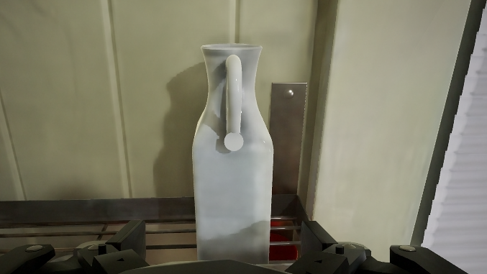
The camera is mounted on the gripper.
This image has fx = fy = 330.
How far do I shift left or right to line up with the point at x=283, y=74, in cm? Round it.
=> Lining my fingers up with the point at x=283, y=74 takes a sideways move of 4 cm right.
How far do I shift left or right to line up with the point at x=458, y=99, in cm? Round it.
=> Lining my fingers up with the point at x=458, y=99 takes a sideways move of 25 cm right.
How far do I shift left or right to line up with the point at x=12, y=160, in cm? Round it.
=> Lining my fingers up with the point at x=12, y=160 takes a sideways move of 16 cm left.
Up or down relative to the camera picture to get the arm pointing at the point at x=12, y=160?
=> In this camera frame, the fingers aim at the point at x=12, y=160 once they move up.
How far is it from the fingertips to the white ceramic jug at x=226, y=224, in cm? Round it.
=> Measured at the fingertips, my distance to the white ceramic jug at x=226, y=224 is 2 cm.
How deep is the point at x=458, y=99 relative to the fingertips, in the gripper's pointing direction, in cm? Round it.
=> Counting only the direction the gripper points, the point at x=458, y=99 is ahead of the jaw tips by 20 cm.
What's the remaining forward stroke to the point at x=283, y=74, in cm? Round it.
=> Ignoring sideways offset, the point at x=283, y=74 is ahead of the fingertips along the tool axis by 7 cm.
How far forward, along the gripper's axis, is the point at x=12, y=160 from the tips of the jaws, in cm? Round it.
=> Measured along the approach axis, the fingertips are short of the point at x=12, y=160 by 8 cm.
